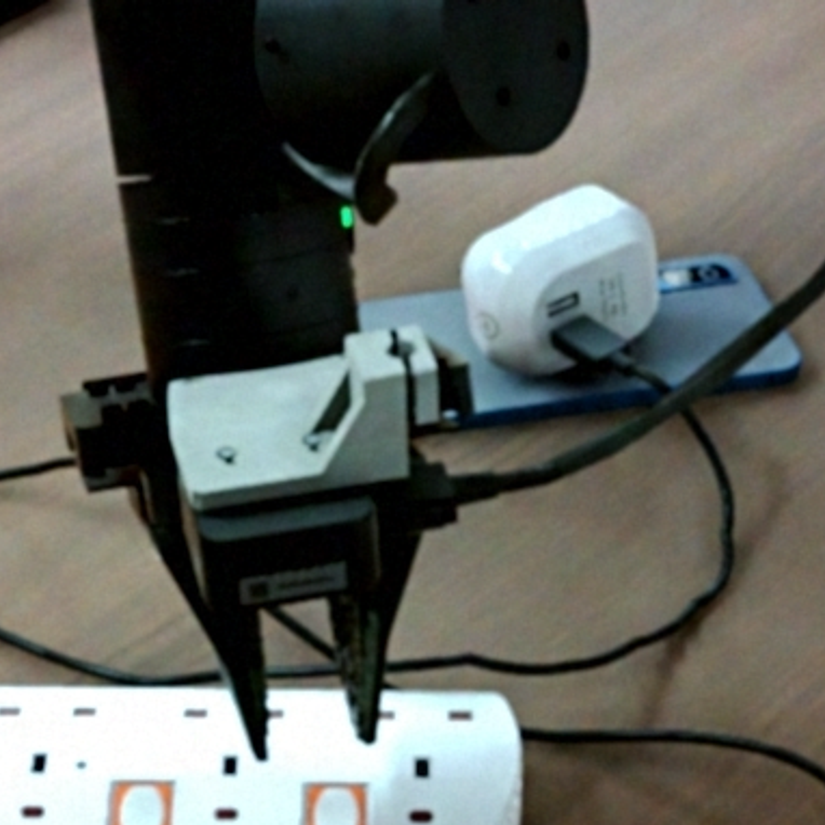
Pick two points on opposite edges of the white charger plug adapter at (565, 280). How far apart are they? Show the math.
Actual size: about 6.9 cm
Opposite edges: (468, 324), (654, 240)
Size in pixels = sqrt((654 - 468)^2 + (324 - 240)^2) = 204 px
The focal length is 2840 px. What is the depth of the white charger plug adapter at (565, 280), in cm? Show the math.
Depth = focal length * actual size / size in pixels = 2840 * 6.9 / 204 = 96.1 cm
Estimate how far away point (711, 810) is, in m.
0.829
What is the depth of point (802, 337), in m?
1.015
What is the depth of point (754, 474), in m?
0.953
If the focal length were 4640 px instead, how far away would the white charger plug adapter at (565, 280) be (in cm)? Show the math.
Depth = focal length * actual size / size in pixels = 4640 * 6.9 / 204 = 156.9 cm
